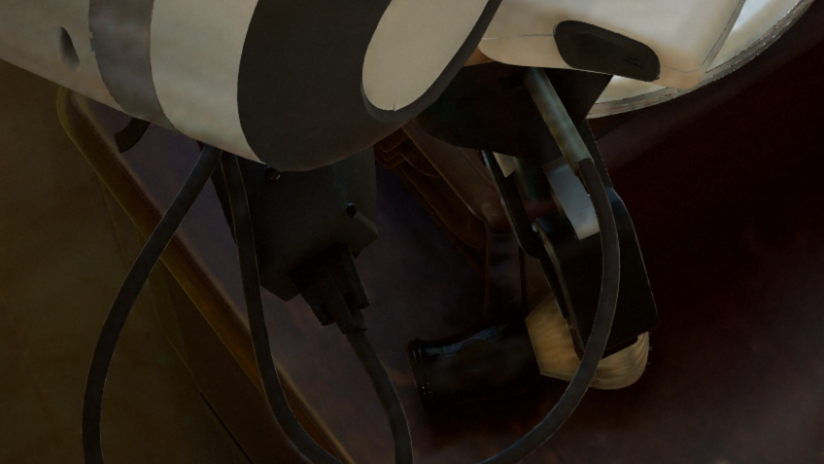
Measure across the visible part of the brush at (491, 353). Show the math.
Physical size: about 3.6 cm
Edge pixels: (480, 320), (506, 397)
Apparent size = sqrt((506 - 480)^2 + (397 - 320)^2) = 81 px
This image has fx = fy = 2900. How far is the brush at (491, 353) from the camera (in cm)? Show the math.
Distance = focal length * physical size / apparent size = 2900 * 3.6 / 81 = 128.9 cm
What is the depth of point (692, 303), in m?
1.319
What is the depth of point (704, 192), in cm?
131.1
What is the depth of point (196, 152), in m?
1.372
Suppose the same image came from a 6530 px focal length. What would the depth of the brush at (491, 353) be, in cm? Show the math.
Distance = focal length * physical size / apparent size = 6530 * 3.6 / 81 = 290.2 cm
